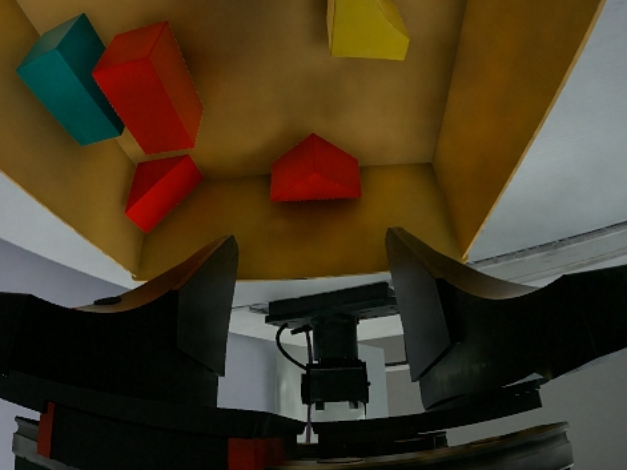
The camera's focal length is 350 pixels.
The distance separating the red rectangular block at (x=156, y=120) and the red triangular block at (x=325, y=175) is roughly 8.2 centimetres.
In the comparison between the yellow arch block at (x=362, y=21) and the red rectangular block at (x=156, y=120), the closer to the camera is the yellow arch block.
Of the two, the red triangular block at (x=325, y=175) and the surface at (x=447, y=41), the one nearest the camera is the surface at (x=447, y=41).
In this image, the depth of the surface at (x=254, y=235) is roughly 18.6 centimetres.
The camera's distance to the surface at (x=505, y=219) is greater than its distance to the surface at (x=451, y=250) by 10.0 centimetres.
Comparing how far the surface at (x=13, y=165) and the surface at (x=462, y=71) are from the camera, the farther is the surface at (x=462, y=71).
